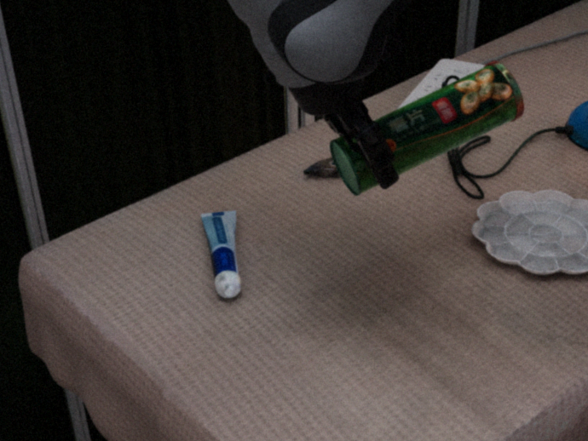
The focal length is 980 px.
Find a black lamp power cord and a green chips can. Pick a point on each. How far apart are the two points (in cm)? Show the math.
Black lamp power cord: at (456, 168), depth ≈ 134.4 cm
Green chips can: at (427, 134), depth ≈ 106.4 cm
Offset across the image ≈ 10.5 cm
Depth offset = 134.4 - 106.4 = 28.0 cm
Distance = sqrt(offset across the image^2 + depth offset^2) = sqrt(10.5^2 + 28.0^2) = 29.9 cm
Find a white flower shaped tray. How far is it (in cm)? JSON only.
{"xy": [510, 231], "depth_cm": 123.2}
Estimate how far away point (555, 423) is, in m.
1.01
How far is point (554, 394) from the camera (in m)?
1.01
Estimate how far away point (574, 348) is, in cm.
105.8
